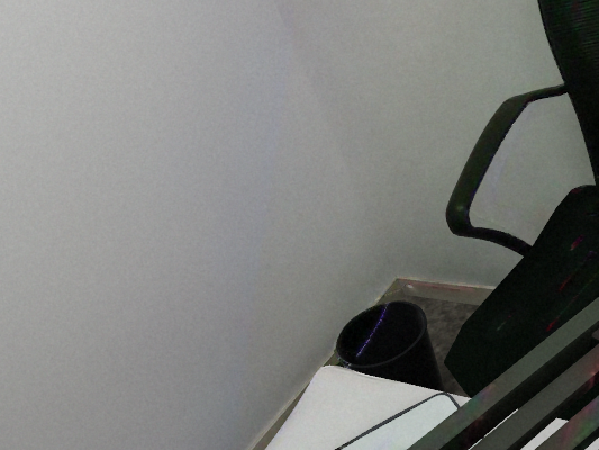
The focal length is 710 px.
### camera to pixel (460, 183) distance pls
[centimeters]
106.3

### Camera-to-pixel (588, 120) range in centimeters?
113.8

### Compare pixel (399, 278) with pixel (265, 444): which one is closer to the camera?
pixel (265, 444)

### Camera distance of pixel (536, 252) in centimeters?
119.5

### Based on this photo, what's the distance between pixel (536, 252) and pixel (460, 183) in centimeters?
23.3

